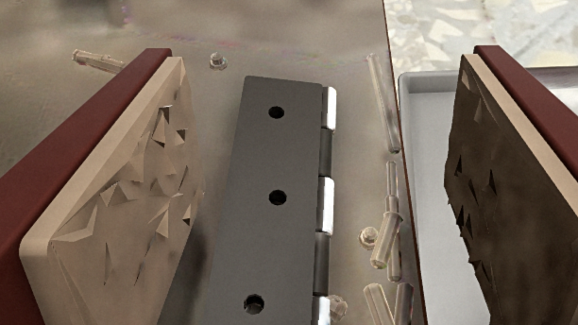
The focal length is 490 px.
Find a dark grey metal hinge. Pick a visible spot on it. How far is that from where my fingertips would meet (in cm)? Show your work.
Where the fingertips would meet: at (323, 124), depth ≈ 7.3 cm
Dark grey metal hinge: at (283, 142), depth ≈ 9.7 cm
Ahead = object depth - fingertip depth = 9.7 - 7.3 = 2.4 cm
Right of the fingertips ≈ -0.8 cm
Down from the fingertips ≈ 0.2 cm
Distance = √(ahead² + right² + down²) = √(2.4² + (-0.8)² + 0.2²) = 2.5 cm
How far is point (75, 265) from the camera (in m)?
0.037
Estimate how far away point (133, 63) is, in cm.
6.2
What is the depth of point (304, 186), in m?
0.092
